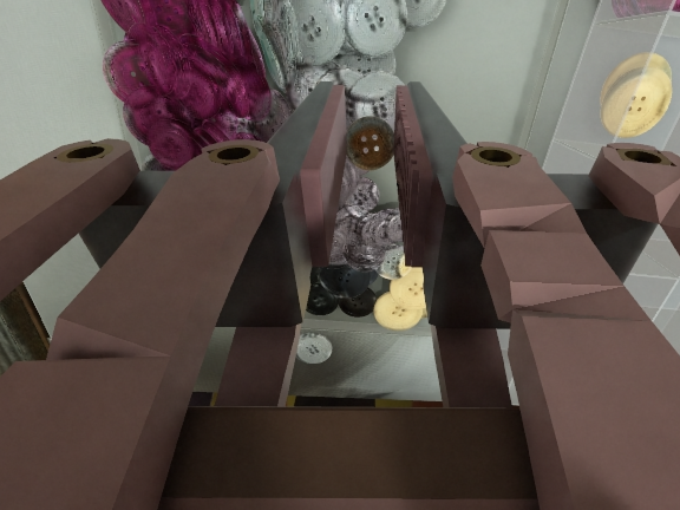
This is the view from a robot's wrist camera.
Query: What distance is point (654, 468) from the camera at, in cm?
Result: 1.5
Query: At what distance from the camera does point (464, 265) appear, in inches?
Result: 1.9
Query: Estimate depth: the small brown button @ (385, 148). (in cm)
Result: 10.9
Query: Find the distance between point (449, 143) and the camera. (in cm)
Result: 6.0
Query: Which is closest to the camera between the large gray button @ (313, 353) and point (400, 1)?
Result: point (400, 1)
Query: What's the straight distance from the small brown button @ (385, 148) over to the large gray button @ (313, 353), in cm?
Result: 17.1
